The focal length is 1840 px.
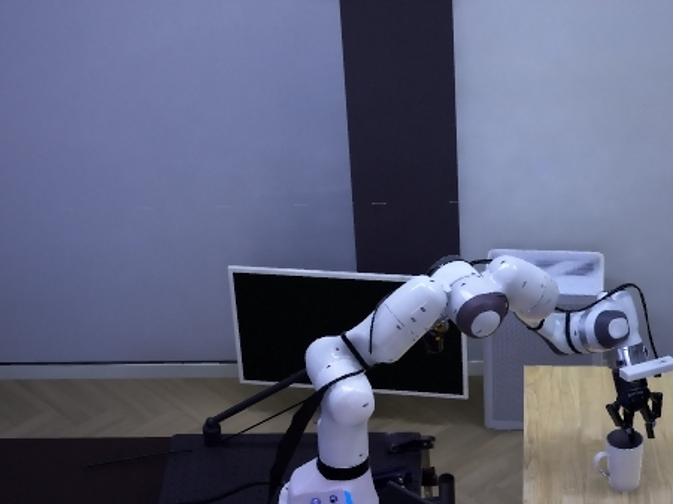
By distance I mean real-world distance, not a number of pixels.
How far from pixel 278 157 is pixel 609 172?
1.00 metres

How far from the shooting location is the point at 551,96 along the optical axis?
5.42 metres

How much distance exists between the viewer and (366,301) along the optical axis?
5.48m

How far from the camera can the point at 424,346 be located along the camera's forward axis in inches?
217.38

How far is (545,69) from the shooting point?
538.2 cm

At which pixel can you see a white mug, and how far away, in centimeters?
(621, 449), 421.2 centimeters

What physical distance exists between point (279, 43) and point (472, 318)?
1.75 metres

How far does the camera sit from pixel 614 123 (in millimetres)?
5455

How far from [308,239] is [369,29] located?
0.74 metres

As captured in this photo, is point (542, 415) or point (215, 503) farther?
point (542, 415)

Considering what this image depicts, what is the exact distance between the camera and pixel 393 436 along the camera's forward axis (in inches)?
173.06

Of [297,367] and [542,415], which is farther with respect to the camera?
[297,367]

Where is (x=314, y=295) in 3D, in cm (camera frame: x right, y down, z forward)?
(-6.7, 13.2, 551.1)

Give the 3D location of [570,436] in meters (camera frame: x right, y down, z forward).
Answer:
(0.570, 0.448, 4.479)

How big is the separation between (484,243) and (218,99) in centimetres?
94.0

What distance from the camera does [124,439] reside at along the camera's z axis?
14.612ft

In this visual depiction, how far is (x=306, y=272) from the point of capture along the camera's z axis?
5.47 metres

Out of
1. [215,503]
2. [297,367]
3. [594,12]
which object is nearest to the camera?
[215,503]
